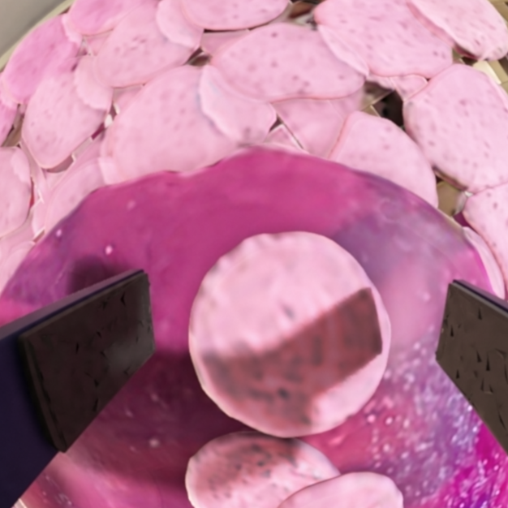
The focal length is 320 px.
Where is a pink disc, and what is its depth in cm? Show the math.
Location: (321, 333)
Endpoints: (216, 262), (361, 407)
Apparent size = sqrt((361 - 216)^2 + (407 - 262)^2) = 205 px
Real size: about 8.2 cm
Distance = focal length * real size / apparent size = 320 * 8.2 / 205 = 12.8 cm
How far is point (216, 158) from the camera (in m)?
0.143
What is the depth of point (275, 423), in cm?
11.8
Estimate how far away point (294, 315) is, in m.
0.120
